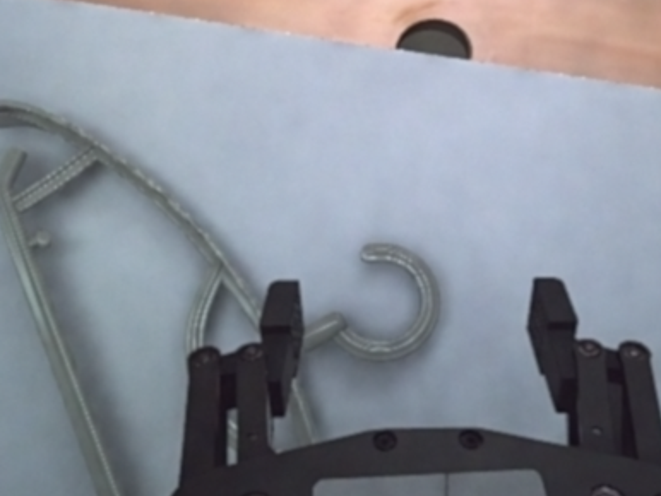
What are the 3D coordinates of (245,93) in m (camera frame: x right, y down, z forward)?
(-0.051, -0.095, 0.377)

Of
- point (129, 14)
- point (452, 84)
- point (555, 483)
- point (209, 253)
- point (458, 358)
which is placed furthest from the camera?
point (129, 14)

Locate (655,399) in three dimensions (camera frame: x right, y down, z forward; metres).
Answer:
(0.068, 0.032, 0.122)

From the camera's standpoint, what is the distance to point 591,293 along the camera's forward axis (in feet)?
1.043

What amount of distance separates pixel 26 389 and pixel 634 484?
314mm

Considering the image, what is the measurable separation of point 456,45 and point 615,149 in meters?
0.135

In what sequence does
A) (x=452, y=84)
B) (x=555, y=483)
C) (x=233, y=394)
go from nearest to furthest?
(x=555, y=483)
(x=233, y=394)
(x=452, y=84)

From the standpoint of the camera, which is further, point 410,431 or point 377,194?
point 377,194

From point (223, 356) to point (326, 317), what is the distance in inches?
6.83

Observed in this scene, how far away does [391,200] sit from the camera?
0.346 metres

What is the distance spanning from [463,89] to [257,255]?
0.158 meters

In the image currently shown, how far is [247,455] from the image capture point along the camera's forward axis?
121mm

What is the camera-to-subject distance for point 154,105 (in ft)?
1.251

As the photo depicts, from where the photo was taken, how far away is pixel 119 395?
1.089 feet

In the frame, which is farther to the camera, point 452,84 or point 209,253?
point 452,84

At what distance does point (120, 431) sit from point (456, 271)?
0.189 meters

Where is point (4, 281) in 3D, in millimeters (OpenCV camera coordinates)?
(-175, 17, 358)

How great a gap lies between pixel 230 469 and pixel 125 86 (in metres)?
0.325

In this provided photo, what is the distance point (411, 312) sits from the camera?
1.071 feet

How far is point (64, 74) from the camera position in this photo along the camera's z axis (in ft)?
1.295

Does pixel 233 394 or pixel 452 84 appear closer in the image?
pixel 233 394

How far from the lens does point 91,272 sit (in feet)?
1.160

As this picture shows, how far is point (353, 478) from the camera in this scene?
11.0 centimetres
